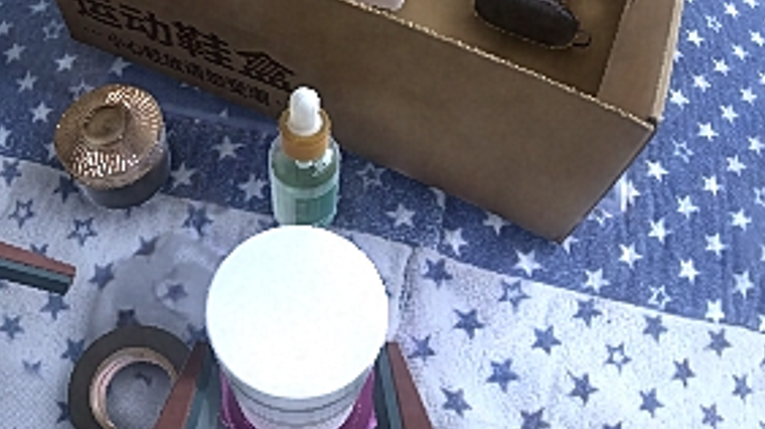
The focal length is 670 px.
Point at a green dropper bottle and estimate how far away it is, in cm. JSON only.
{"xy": [302, 194], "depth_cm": 27.5}
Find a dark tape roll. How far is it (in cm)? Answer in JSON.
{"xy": [118, 348], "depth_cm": 28.1}
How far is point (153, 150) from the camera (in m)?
0.292
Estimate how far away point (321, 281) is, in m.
0.181
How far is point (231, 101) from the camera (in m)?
0.345
